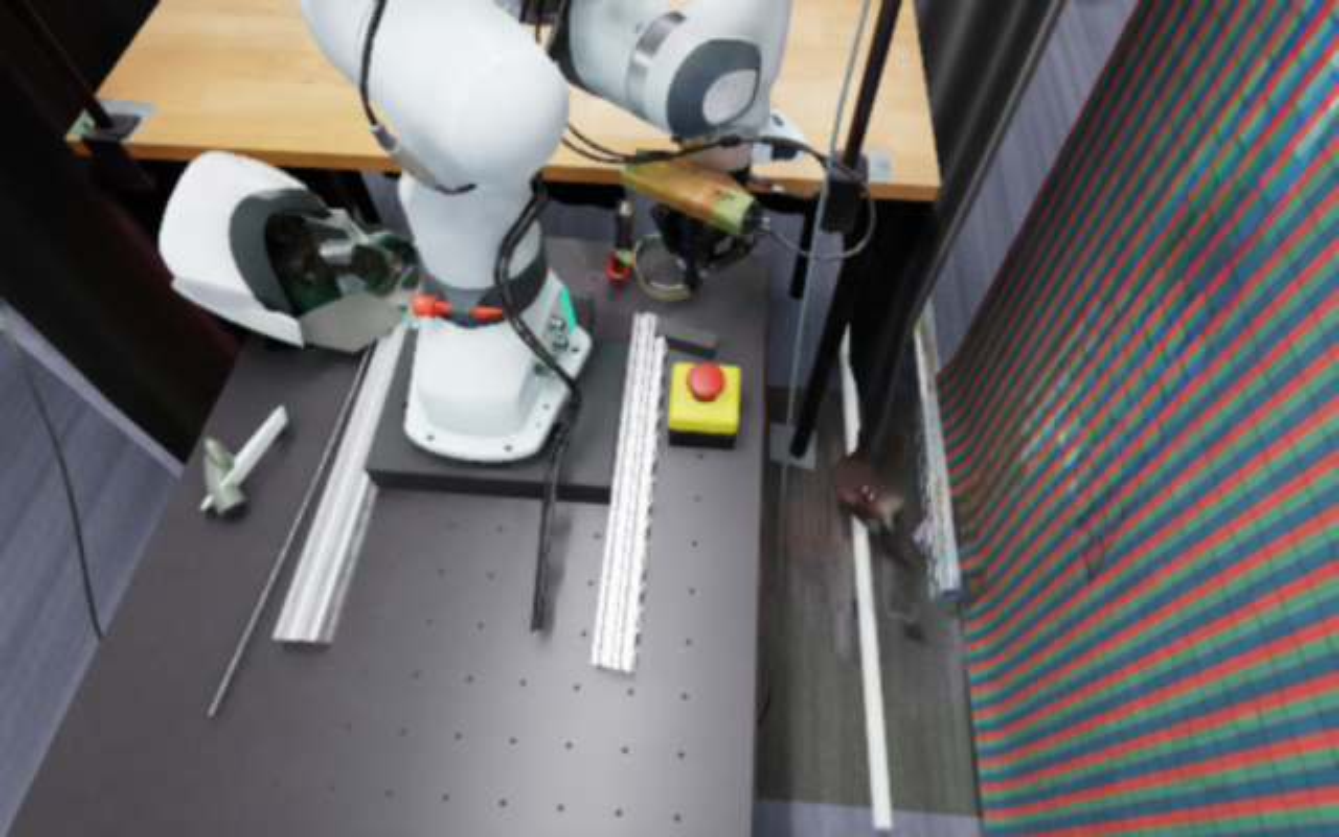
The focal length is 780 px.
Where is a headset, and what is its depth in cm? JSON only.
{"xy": [247, 289], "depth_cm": 78.1}
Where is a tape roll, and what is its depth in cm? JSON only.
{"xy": [655, 289], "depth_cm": 92.4}
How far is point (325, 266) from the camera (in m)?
0.921
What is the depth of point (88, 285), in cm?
115.0
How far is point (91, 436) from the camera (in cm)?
182.1
